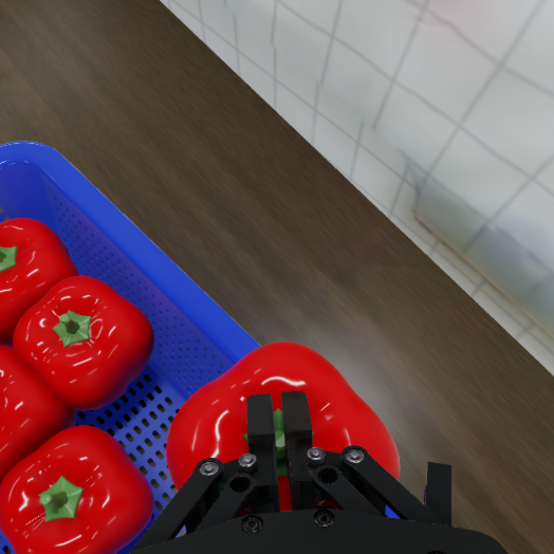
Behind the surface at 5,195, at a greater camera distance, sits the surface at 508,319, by 16 cm.
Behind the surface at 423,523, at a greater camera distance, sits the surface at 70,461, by 17 cm.
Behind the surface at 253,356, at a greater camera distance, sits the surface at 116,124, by 32 cm.
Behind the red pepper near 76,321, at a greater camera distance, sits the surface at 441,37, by 7 cm.
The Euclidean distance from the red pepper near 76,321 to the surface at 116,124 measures 26 cm.
